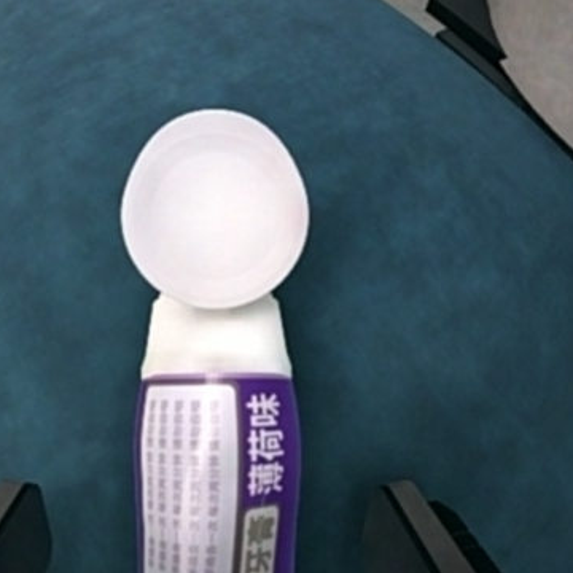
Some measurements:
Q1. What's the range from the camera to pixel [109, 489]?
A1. about 103 millimetres

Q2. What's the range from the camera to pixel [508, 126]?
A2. about 167 millimetres

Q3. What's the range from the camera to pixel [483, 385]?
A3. about 128 millimetres

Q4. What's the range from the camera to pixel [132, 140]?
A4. about 138 millimetres

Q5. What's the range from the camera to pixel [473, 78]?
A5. about 174 millimetres

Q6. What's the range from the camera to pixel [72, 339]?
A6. about 114 millimetres

